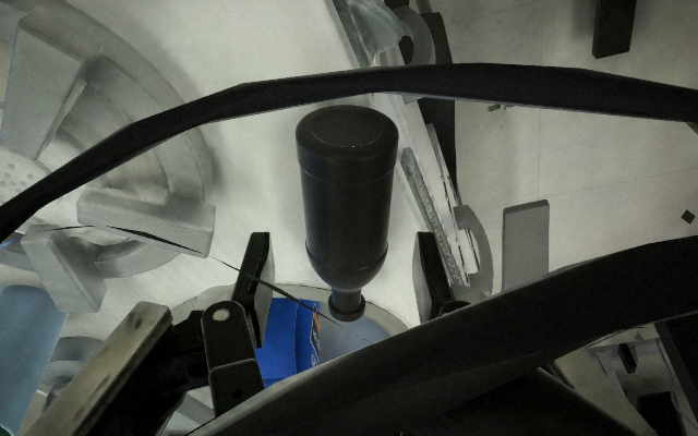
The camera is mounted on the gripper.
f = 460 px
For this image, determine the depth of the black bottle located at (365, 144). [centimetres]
14.4 centimetres
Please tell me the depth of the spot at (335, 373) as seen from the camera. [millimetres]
25 millimetres
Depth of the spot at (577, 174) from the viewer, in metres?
1.336 metres
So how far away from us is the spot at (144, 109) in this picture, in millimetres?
149 millimetres
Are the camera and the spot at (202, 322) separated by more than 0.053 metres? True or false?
True
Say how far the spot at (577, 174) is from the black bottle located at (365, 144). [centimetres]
136.5 centimetres
